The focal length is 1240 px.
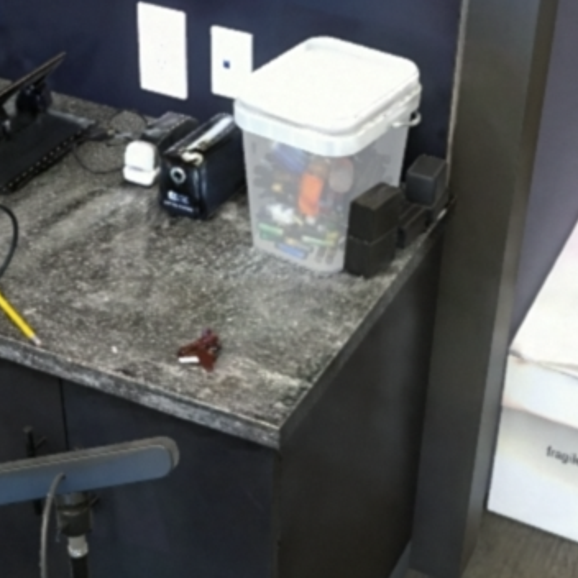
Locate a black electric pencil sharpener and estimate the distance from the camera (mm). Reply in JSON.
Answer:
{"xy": [219, 156], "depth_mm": 1870}

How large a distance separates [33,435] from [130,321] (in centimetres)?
22.3

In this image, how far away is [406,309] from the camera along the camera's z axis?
6.283 ft

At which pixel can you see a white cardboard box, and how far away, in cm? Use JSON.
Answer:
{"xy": [544, 488], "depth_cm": 248.3}

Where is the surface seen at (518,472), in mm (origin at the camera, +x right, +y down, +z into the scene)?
(465, 372, 2494)

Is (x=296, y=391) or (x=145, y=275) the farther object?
(x=145, y=275)

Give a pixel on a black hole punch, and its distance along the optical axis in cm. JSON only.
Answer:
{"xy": [18, 160], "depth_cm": 198.2}

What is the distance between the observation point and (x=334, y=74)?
1746 mm

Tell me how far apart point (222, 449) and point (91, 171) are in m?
0.607

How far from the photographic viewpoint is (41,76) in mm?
2029

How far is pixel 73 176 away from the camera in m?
1.982

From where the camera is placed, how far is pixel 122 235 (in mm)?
1842

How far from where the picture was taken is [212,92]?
6.798ft

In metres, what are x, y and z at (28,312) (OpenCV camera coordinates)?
(-0.345, 0.032, 1.678)

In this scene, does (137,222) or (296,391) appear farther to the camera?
(137,222)

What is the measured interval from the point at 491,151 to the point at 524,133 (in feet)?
0.186

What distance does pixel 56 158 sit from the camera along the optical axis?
6.601ft

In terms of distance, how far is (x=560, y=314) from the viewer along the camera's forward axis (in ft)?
7.987

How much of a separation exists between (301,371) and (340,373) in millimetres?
126
